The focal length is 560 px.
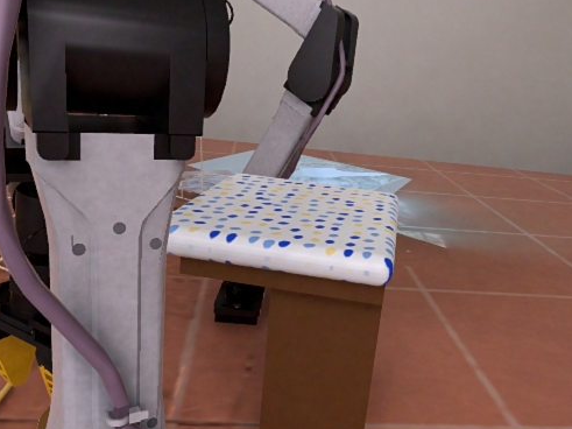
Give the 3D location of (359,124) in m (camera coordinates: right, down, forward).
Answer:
(0.315, -0.386, 2.380)

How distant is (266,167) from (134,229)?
590 mm

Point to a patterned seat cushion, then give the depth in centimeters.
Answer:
(225, 212), 55.5 centimeters

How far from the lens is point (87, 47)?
21.7 cm

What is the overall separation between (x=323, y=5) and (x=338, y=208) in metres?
0.30

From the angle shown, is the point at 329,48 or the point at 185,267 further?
the point at 329,48

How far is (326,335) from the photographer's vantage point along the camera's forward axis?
51.8cm

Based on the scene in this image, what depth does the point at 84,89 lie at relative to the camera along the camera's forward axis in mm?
226

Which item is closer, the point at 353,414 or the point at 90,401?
the point at 90,401

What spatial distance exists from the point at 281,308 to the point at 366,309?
0.259ft

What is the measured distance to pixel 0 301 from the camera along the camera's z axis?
1.649 feet

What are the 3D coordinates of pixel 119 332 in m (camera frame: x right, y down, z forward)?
(-0.075, 0.054, 0.259)

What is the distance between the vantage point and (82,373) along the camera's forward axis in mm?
259

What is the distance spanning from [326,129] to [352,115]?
124 mm

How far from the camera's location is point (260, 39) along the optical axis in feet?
7.56

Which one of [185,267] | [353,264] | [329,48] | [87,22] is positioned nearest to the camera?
[87,22]

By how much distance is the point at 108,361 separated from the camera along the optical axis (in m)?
0.25

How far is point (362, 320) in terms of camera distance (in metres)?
0.51
